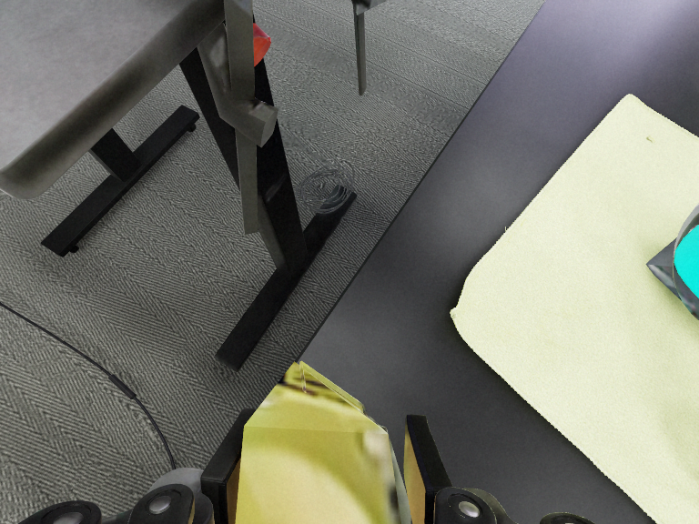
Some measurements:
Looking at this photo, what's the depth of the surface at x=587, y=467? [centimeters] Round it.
24 cm
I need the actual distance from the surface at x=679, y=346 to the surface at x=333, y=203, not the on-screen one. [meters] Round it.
0.89 m
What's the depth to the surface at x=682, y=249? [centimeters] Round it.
21 cm
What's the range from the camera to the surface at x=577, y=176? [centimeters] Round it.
33 cm
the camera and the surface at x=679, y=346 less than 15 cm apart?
no
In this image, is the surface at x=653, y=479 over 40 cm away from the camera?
no
